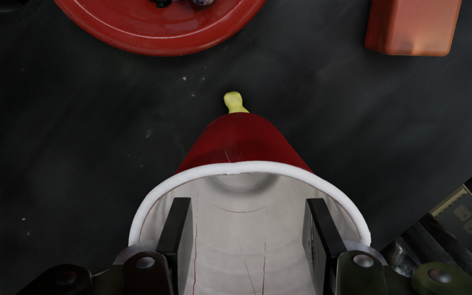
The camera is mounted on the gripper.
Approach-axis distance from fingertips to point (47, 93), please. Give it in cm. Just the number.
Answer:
18.1
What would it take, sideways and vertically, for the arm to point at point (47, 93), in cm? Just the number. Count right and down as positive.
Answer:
(-16.9, -1.8)
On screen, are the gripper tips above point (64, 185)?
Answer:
no
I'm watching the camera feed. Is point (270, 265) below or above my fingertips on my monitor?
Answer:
below
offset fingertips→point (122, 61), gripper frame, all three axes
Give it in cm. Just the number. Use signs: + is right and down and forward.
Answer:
(-10.1, -4.5, 18.2)
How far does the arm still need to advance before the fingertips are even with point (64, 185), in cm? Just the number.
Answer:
18.3
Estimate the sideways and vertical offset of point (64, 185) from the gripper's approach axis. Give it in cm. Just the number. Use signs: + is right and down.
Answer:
(-16.8, 7.0)
